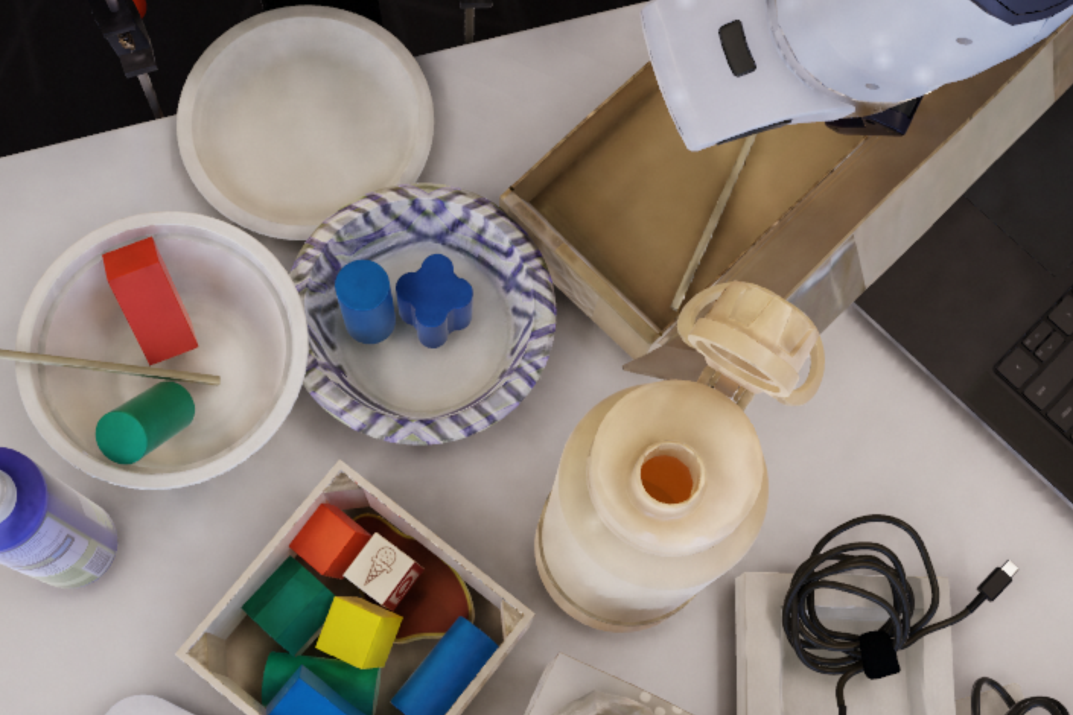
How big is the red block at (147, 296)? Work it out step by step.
Real span ≈ 6.5 cm
Opposite edges: (124, 246), (174, 355)
Apparent span = √((174 − 124)² + (355 − 246)²) = 120 px
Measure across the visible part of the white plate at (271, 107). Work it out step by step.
Real span ≈ 15.1 cm
Opposite edges: (188, 175), (413, 57)
Apparent span = √((413 − 188)² + (175 − 57)²) = 254 px
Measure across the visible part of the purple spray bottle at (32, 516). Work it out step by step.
Real span ≈ 4.8 cm
Opposite edges: (4, 564), (56, 477)
Apparent span = √((56 − 4)² + (564 − 477)²) = 101 px
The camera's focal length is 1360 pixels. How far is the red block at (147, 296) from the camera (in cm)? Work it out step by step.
Depth = focal length × real span ÷ apparent span = 1360 × 6.5 ÷ 120 = 73.7 cm
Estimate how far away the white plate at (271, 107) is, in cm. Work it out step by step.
Depth = focal length × real span ÷ apparent span = 1360 × 15.1 ÷ 254 = 80.9 cm
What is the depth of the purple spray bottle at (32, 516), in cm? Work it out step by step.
Depth = focal length × real span ÷ apparent span = 1360 × 4.8 ÷ 101 = 64.6 cm
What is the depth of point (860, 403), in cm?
78.8
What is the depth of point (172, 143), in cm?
81.3
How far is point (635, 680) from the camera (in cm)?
74.9
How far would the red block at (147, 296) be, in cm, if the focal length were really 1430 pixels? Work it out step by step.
Depth = focal length × real span ÷ apparent span = 1430 × 6.5 ÷ 120 = 77.5 cm
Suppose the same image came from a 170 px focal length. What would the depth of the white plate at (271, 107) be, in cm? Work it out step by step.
Depth = focal length × real span ÷ apparent span = 170 × 15.1 ÷ 254 = 10.1 cm
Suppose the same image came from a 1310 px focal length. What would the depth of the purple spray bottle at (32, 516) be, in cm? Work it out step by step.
Depth = focal length × real span ÷ apparent span = 1310 × 4.8 ÷ 101 = 62.3 cm
